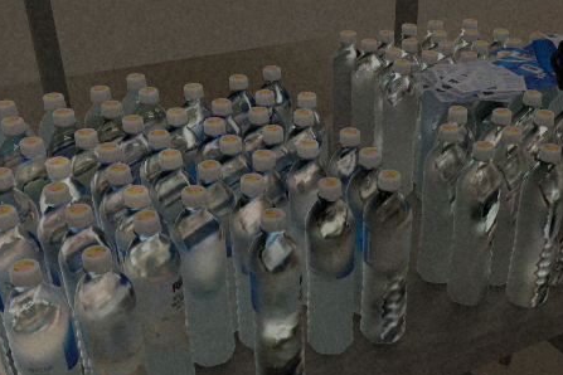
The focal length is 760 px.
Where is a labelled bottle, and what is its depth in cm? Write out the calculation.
Pixel: (285, 282)
Edges: (250, 302), (303, 300)
Size in the image = √((303 − 250)² + (302 − 300)²) = 53 px
Actual size ≈ 6.1 cm
Depth = focal length × actual size / size in the image = 760 × 6.1 / 53 = 87.5 cm
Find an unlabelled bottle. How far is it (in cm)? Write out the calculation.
Pixel: (471, 235)
Edges: (453, 221), (497, 225)
Size in the image = √((497 − 453)² + (225 − 221)²) = 44 px
Actual size ≈ 6.1 cm
Depth = focal length × actual size / size in the image = 760 × 6.1 / 44 = 105.4 cm
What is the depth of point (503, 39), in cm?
145.4
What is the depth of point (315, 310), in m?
0.99
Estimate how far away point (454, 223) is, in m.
1.07
